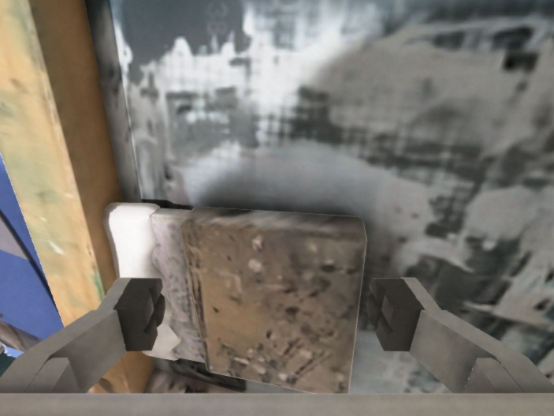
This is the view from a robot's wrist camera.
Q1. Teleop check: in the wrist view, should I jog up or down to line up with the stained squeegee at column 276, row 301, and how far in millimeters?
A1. 17 mm down

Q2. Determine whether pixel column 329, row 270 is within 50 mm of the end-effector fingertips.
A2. yep

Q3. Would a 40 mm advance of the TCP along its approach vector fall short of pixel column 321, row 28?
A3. nope

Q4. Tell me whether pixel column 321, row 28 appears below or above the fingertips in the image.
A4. above

